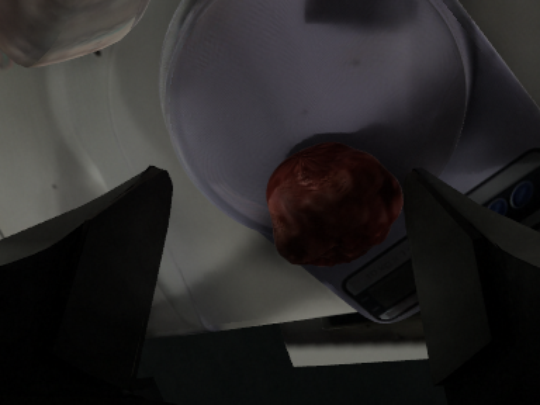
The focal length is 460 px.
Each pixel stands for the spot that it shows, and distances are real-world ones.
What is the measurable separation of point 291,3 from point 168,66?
0.067 m

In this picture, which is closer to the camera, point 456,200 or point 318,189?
point 456,200

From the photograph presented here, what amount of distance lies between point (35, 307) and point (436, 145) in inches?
7.66

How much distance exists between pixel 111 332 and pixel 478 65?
0.655 ft

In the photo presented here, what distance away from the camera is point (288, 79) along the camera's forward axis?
214mm

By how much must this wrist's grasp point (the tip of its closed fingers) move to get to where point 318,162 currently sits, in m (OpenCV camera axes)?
(0.019, -0.007, 0.072)

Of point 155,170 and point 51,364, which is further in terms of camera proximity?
point 155,170

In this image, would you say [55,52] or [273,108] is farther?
[273,108]

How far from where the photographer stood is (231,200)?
24.5 cm

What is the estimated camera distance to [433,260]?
11.7 centimetres

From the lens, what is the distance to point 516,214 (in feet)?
0.845

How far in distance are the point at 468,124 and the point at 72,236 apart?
203 millimetres

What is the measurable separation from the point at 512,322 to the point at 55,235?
0.089 metres

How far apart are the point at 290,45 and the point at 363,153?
60 mm

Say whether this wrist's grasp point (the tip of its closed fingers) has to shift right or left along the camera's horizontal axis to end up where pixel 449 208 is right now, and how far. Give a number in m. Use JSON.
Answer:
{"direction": "right", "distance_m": 0.037}

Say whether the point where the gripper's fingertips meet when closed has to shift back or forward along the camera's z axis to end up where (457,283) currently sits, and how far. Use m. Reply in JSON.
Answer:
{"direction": "back", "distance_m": 0.045}

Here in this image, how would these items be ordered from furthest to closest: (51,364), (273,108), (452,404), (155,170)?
(273,108) > (155,170) > (452,404) > (51,364)

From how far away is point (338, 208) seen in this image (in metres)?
0.212

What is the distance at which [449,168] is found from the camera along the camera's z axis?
0.244 meters

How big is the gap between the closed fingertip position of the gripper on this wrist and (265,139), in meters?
0.087

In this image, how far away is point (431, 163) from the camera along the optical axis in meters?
0.230

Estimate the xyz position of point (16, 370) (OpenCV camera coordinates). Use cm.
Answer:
(-4.3, 2.9, 7.9)

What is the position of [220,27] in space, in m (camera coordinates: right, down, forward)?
(-0.022, -0.078, 0.205)

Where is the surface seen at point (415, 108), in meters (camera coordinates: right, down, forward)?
(0.070, -0.045, 0.217)

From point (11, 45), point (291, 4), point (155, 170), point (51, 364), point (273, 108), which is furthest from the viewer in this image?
point (273, 108)

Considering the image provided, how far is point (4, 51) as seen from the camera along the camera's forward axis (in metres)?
0.165

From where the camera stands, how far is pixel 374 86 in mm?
213
